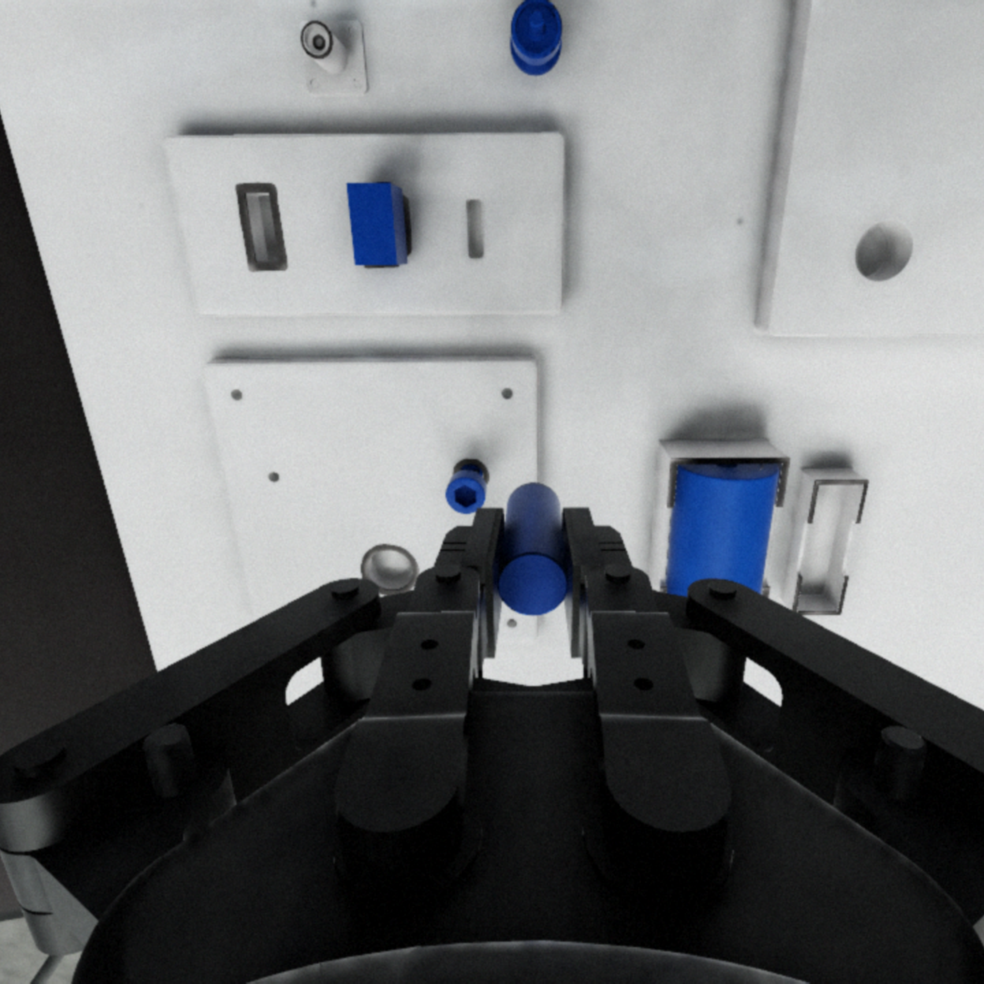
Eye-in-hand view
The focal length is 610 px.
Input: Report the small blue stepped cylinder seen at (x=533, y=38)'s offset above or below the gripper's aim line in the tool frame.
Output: up: 12.7 cm
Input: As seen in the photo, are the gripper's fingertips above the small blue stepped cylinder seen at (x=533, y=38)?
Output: no
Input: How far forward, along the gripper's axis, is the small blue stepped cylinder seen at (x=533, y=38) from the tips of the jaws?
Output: approx. 5.2 cm
